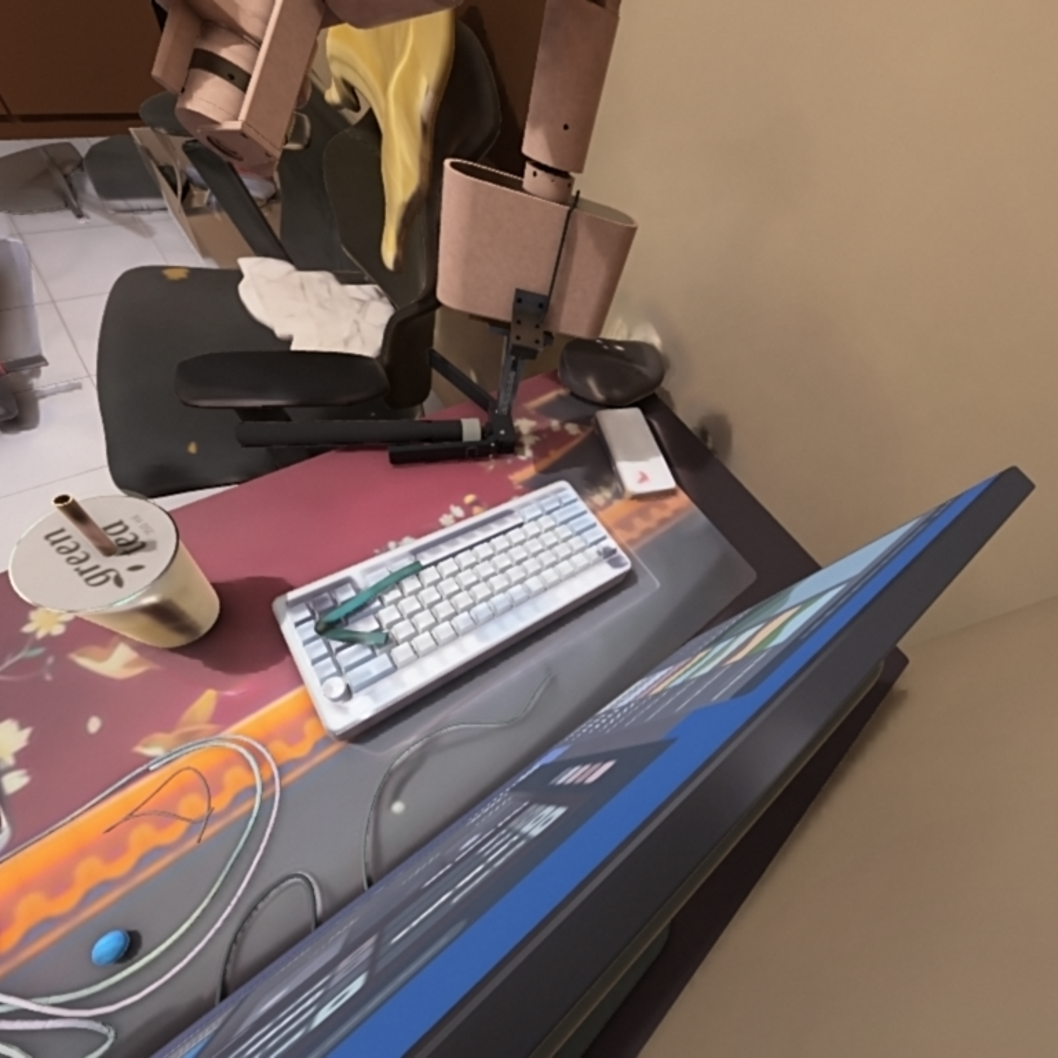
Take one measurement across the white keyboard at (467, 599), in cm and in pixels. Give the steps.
Physical size ≈ 30.9 cm
Endpoints: (300, 673), (611, 537)
Size in the image = √((611 - 300)² + (673 - 537)²) = 339 px
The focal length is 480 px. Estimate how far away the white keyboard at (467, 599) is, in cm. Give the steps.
Depth = focal length · physical size / size in the image = 480 · 30.9 / 339 = 43.8 cm
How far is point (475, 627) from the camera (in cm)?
44.4
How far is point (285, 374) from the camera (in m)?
0.62
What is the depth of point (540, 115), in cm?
32.6
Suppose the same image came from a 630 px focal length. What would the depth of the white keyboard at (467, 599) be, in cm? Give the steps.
Depth = focal length · physical size / size in the image = 630 · 30.9 / 339 = 57.4 cm
